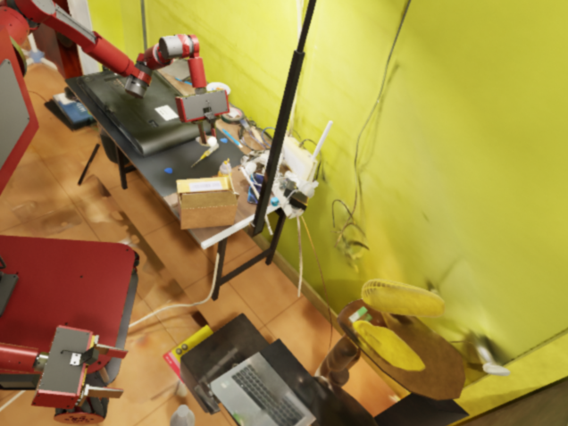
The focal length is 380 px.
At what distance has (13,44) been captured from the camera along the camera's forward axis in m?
0.888

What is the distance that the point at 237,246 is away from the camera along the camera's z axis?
2155 millimetres

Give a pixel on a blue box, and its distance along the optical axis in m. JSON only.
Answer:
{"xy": [70, 109], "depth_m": 2.490}

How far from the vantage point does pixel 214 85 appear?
1.782 meters

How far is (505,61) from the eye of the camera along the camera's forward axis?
92.2cm

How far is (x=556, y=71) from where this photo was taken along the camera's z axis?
856 mm

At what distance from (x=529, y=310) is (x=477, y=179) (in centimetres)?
42.9

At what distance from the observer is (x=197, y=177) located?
145.6cm

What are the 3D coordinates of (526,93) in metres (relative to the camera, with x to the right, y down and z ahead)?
(0.582, -0.287, 0.916)

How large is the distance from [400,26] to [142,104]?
105.8 centimetres

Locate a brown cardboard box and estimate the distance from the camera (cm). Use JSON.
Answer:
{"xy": [208, 212], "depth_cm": 125.8}

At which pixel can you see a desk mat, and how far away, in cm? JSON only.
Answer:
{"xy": [180, 170], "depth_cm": 146.2}

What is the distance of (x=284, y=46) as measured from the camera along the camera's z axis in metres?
1.430

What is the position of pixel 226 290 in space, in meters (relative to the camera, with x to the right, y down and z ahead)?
(-0.296, 0.399, 1.968)

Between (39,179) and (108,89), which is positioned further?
(39,179)

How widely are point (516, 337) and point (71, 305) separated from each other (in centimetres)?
153.9

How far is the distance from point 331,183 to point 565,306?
85.7 cm

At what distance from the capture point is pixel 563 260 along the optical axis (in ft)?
3.311

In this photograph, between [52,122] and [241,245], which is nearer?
[241,245]
